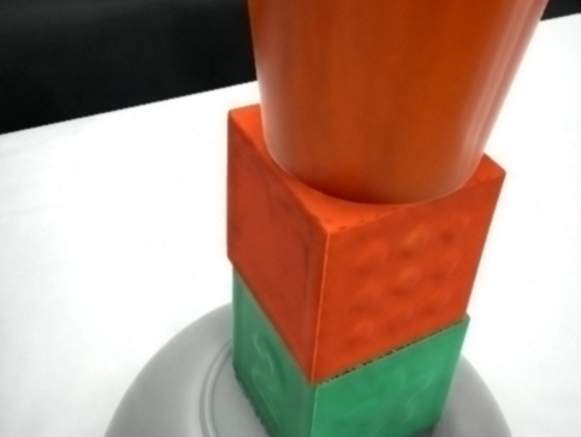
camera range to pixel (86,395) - 0.326 m
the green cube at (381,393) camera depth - 0.204 m
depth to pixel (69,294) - 0.372 m
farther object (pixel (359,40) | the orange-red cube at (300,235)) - the orange-red cube at (300,235)
